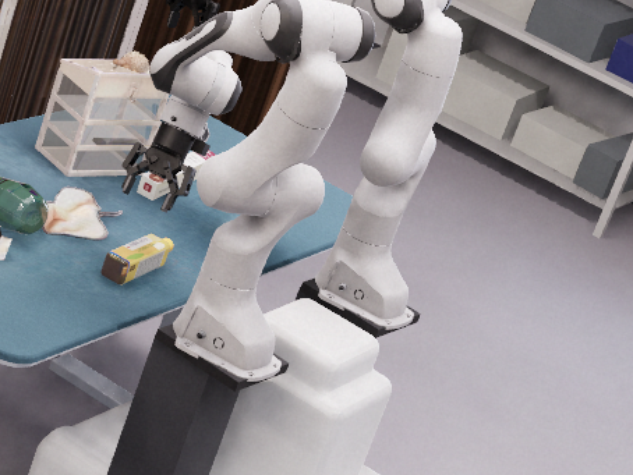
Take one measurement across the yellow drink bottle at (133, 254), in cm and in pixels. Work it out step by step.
True span ≈ 6.7 cm
Edge pixels: (128, 243), (142, 274)
Span in pixels = √((142 − 128)² + (274 − 243)²) = 34 px
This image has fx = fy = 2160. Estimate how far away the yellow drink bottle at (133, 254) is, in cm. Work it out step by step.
Distance = focal length × true span ÷ span in pixels = 2160 × 6.7 ÷ 34 = 425.6 cm
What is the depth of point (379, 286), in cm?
445.6
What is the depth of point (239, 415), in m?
4.311
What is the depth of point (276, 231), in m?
4.031
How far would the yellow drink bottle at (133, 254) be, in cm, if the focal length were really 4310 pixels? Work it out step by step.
Distance = focal length × true span ÷ span in pixels = 4310 × 6.7 ÷ 34 = 849.3 cm
